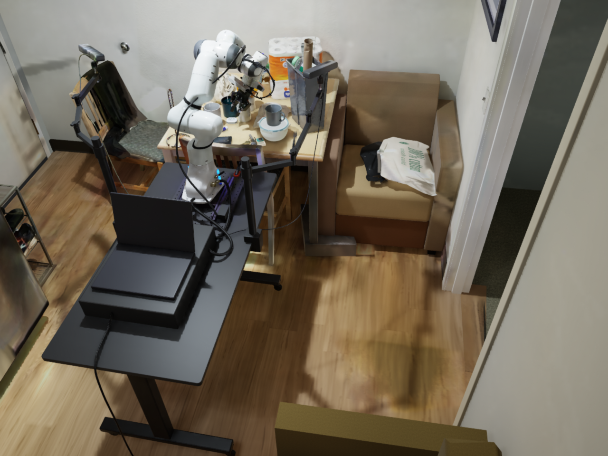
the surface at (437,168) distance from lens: 2.94 m.
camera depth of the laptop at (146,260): 2.06 m.
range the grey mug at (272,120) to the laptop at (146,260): 1.11 m.
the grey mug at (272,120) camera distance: 2.79 m.
